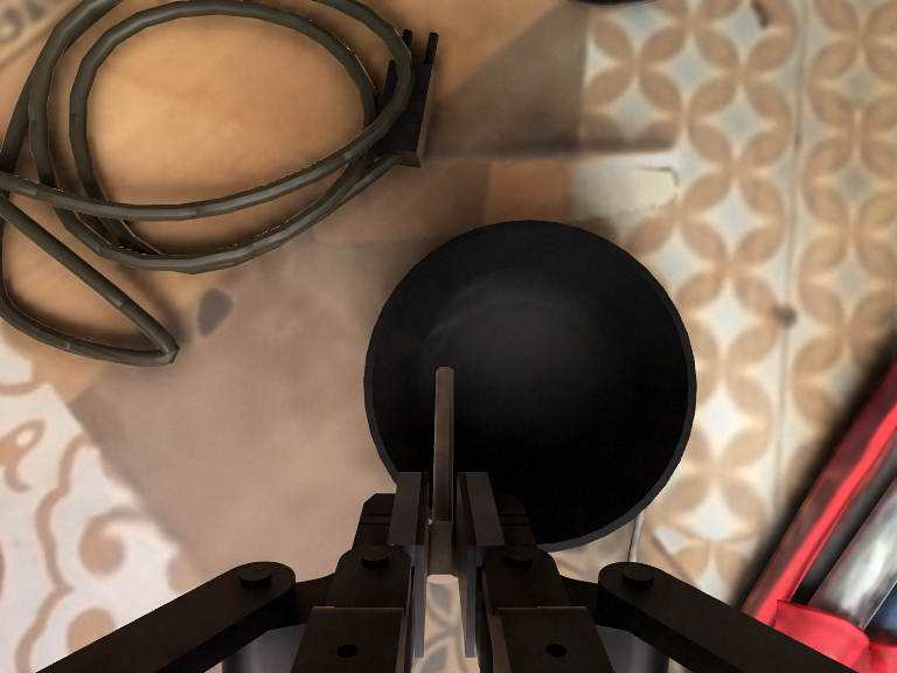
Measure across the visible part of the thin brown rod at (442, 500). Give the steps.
Physical span ≈ 5.6 cm
Edges: (442, 366), (442, 583)
Span in the image = 583 − 366 = 217 px
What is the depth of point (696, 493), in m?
0.25
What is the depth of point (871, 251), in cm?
25.3
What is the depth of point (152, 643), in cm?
9.1
